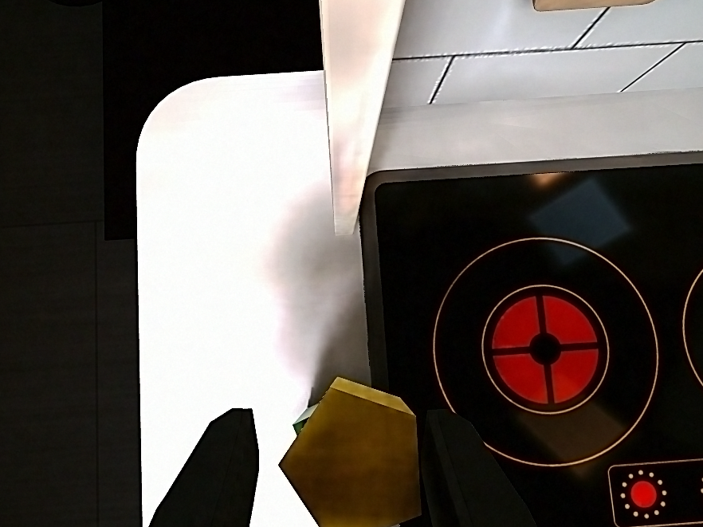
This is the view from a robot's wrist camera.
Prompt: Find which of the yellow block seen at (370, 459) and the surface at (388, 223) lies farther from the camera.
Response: The surface at (388, 223).

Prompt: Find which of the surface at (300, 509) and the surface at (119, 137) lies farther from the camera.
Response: The surface at (119, 137).

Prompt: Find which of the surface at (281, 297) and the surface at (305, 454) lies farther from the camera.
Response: The surface at (281, 297).

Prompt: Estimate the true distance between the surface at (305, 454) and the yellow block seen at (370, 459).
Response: About 0.018 meters.

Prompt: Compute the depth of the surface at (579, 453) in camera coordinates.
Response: About 0.175 meters.

